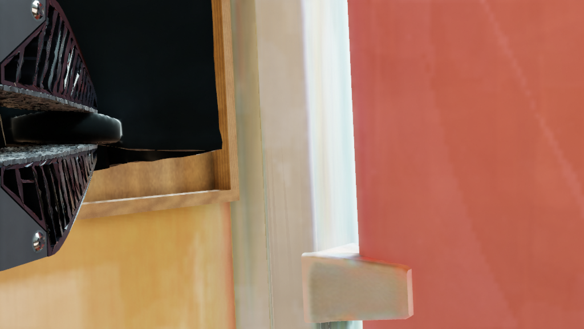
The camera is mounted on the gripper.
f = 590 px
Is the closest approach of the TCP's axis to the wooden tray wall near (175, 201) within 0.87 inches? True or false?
False.
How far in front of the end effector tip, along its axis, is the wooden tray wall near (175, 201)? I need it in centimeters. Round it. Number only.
16
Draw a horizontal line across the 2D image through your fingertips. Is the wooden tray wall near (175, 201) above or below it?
Below.
